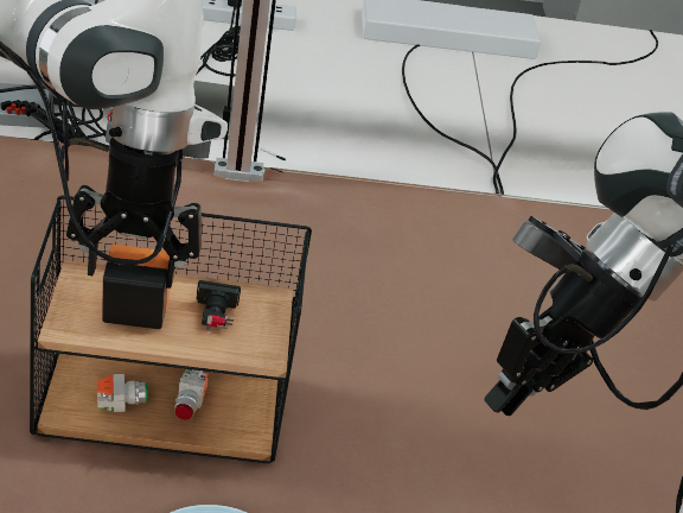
- pixel [447, 108] or the push button switch seen at [193, 390] nearer to camera
- The push button switch seen at [193, 390]
- the black wire shelf seen at [244, 428] or pixel [645, 320] nearer to camera
- The black wire shelf seen at [244, 428]
- pixel [223, 2] or pixel [567, 221] nearer to camera
- Pixel [567, 221]
- pixel [447, 228] or pixel [597, 494] nearer to camera
- Pixel [597, 494]
- How far does the camera sit from pixel [470, 19]?
- Approx. 2.45 m
- Not the pixel distance, the real one: how far is the black wire shelf seen at [244, 428] from the push button switch seen at [193, 390]?
- Approx. 0.08 m
- Estimate the true distance between pixel [447, 228] and pixel [597, 494].
- Approx. 0.56 m
